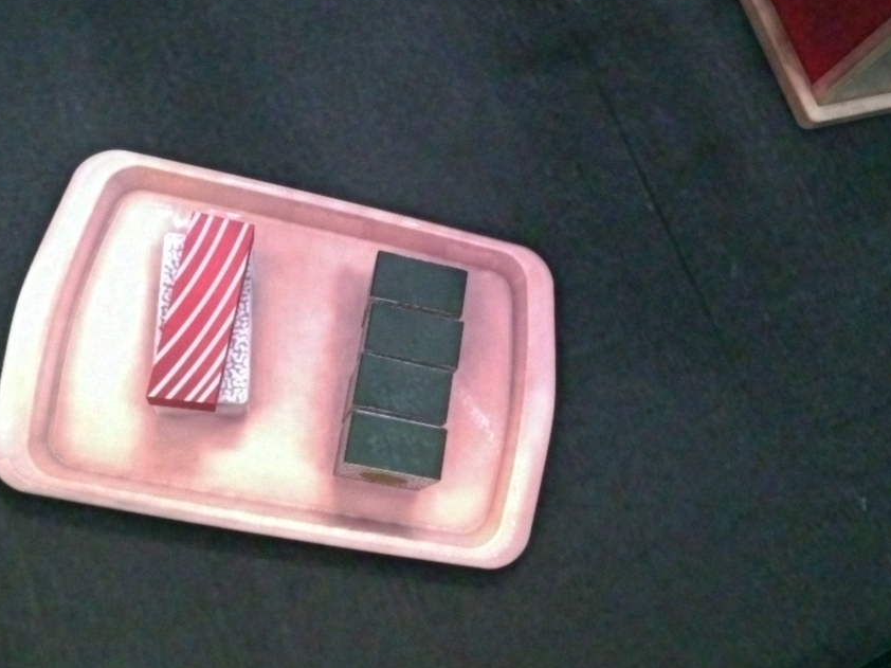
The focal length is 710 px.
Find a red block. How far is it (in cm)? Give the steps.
Location: (195, 306)
Edge pixels: (179, 408), (222, 218)
Size in the image = √((222 − 179)² + (408 − 218)²) = 195 px
Real size ≈ 7.8 cm
Depth = focal length × real size ÷ size in the image = 710 × 7.8 ÷ 195 = 28.4 cm
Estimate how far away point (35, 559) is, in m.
0.274
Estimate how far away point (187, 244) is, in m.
0.278
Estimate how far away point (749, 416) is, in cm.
35.4
